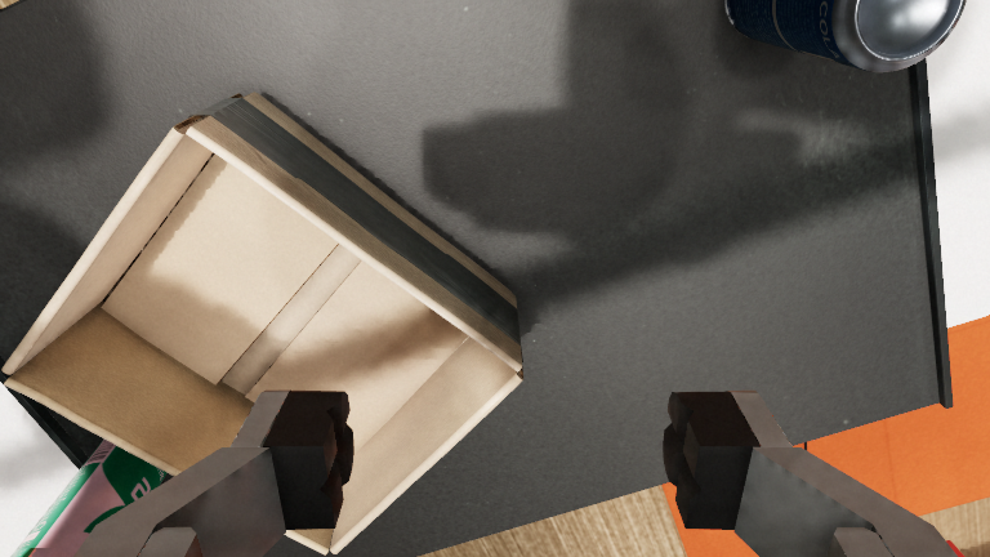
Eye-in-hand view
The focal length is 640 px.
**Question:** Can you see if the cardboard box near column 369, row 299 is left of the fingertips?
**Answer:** yes

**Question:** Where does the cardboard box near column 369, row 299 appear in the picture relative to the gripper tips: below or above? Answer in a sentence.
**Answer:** The cardboard box near column 369, row 299 appears above the gripper tips in the picture.

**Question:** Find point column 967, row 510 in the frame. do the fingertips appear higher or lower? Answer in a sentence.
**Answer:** In the frame, the fingertips appear higher than point column 967, row 510.

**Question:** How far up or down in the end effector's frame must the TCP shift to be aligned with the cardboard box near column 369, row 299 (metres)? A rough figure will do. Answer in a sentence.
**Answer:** For the arm to point straight at the cardboard box near column 369, row 299, its up/down shift in the tool frame is 0.13 m down.

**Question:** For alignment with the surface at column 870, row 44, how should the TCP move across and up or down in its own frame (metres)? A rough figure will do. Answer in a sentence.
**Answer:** The in-plane displacement from the gripper axis to the surface at column 870, row 44 amounts to 0.15 m to the right and 0.05 m up.

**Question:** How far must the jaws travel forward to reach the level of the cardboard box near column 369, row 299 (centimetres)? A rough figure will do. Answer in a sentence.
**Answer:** In the pointing direction, the distance still to close between the jaws and the cardboard box near column 369, row 299 is 29 cm.

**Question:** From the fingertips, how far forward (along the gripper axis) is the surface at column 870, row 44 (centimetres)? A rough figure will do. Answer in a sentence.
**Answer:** The along-axis distance from the fingertips to the surface at column 870, row 44 works out to 17 cm.

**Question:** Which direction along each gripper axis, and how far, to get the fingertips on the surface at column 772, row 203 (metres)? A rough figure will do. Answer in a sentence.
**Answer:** The hand-frame displacement from the fingertips to the surface at column 772, row 203 is 0.18 m to the right, 0.06 m down and 0.30 m forward.

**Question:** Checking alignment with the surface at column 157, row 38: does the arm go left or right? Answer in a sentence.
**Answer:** To bring the tool in line with the surface at column 157, row 38, nudge it left.

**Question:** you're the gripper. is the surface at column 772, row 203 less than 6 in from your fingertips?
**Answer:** no

